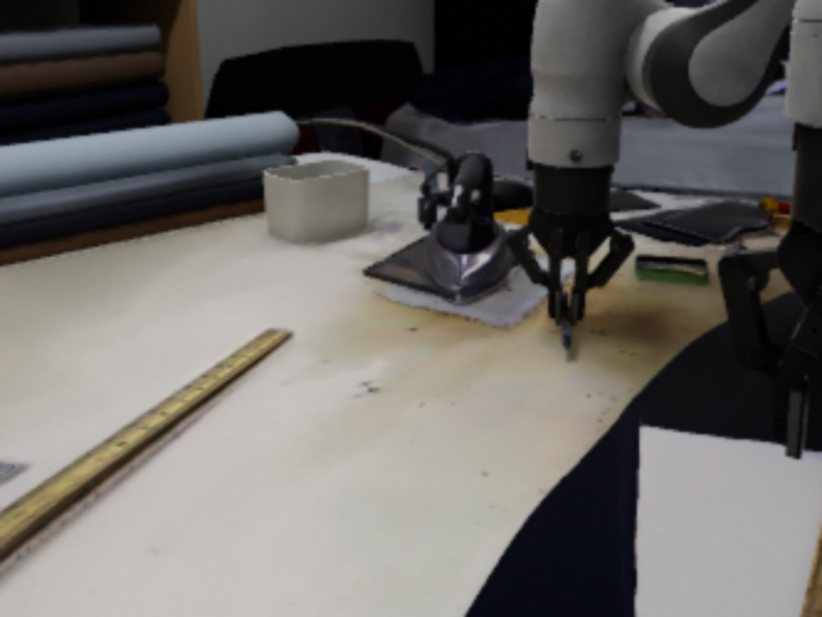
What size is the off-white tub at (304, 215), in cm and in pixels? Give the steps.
True span ≈ 15.6 cm
Edges: (266, 206), (370, 197)
Span in the image = √((370 − 266)² + (206 − 197)²) = 104 px
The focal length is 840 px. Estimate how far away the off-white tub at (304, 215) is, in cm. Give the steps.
Distance from the camera = focal length × true span ÷ span in the image = 840 × 15.6 ÷ 104 = 126.0 cm
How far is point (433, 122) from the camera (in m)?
2.291
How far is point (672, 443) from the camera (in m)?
0.653
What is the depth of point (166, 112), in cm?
184.5
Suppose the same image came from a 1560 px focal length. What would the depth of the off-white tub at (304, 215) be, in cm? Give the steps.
Distance from the camera = focal length × true span ÷ span in the image = 1560 × 15.6 ÷ 104 = 234.0 cm
